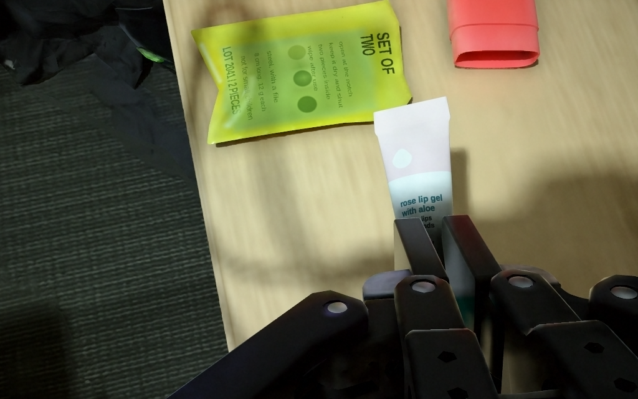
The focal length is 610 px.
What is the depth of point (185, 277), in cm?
103.0
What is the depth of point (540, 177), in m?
0.293
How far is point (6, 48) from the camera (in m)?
1.095
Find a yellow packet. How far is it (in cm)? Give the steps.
Location: (271, 68)
Endpoints: (216, 84), (401, 57)
Size in pixels = √((401 - 216)² + (84 - 57)²) = 187 px
Physical size ≈ 9.1 cm
Depth = focal length · physical size / size in pixels = 610 · 9.1 / 187 = 29.7 cm
